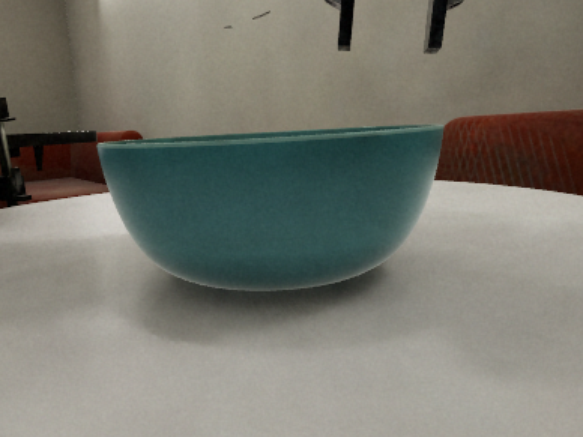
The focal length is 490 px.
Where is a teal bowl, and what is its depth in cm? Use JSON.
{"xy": [235, 236], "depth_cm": 18.4}
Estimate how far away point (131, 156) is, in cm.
19.1
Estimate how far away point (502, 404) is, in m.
0.125
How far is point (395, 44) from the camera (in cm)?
132.0
